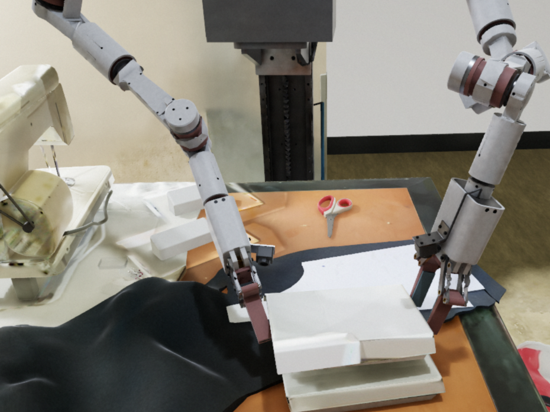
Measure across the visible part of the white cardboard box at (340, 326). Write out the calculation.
Actual size ≈ 20.7 cm
Edge pixels: (271, 334), (423, 317)
Size in pixels = sqrt((423 - 271)^2 + (334 - 317)^2) = 153 px
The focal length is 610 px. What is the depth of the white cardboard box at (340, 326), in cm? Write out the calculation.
Depth = focal length * actual size / size in pixels = 610 * 20.7 / 153 = 82.5 cm
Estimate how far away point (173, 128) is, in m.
0.854
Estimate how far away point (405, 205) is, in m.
1.310
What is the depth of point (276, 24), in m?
1.254
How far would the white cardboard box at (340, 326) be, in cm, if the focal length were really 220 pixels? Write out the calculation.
Depth = focal length * actual size / size in pixels = 220 * 20.7 / 153 = 29.8 cm
